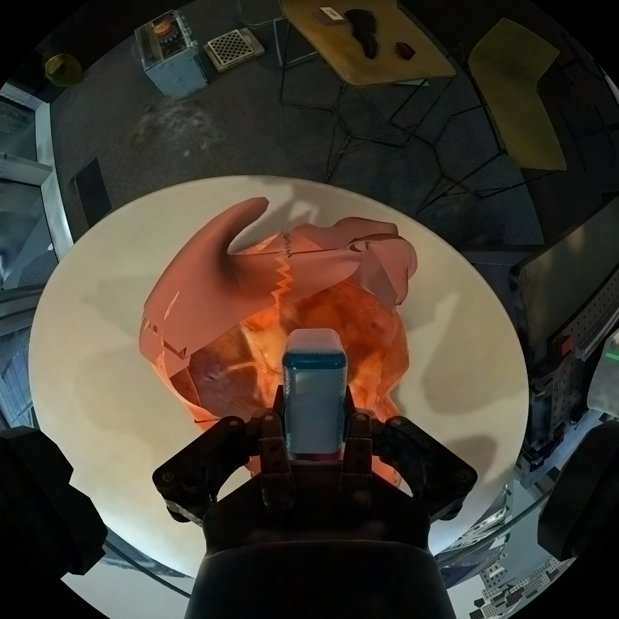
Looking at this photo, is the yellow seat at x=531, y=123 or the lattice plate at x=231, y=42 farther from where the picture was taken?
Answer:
the lattice plate
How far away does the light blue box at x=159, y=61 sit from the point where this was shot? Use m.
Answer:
0.693 m
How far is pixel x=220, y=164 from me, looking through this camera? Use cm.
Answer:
116.5 cm
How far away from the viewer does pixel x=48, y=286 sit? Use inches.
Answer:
8.9 in
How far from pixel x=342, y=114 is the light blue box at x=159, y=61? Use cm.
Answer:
100.8 cm
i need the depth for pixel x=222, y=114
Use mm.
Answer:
1104 mm
